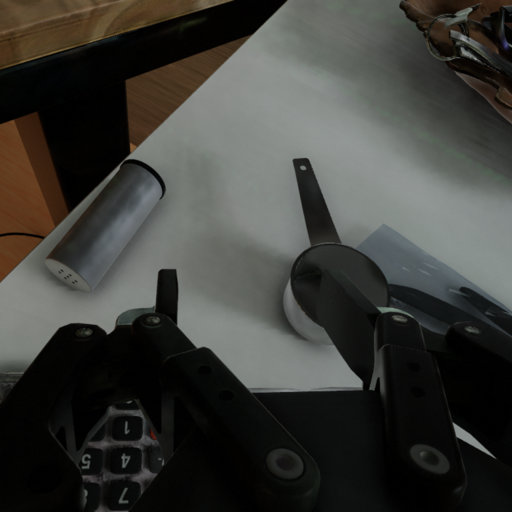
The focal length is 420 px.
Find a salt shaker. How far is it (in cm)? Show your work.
Position in the image: (103, 245)
Opposite edges: (63, 281), (147, 170)
Span in the image = √((147 - 63)² + (281 - 170)²) = 139 px
Physical span ≈ 8.3 cm
Depth = focal length × physical span / span in the image = 420 × 8.3 / 139 = 25.1 cm
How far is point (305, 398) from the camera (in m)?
0.094
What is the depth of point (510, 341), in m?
0.113
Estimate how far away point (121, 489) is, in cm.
18.5
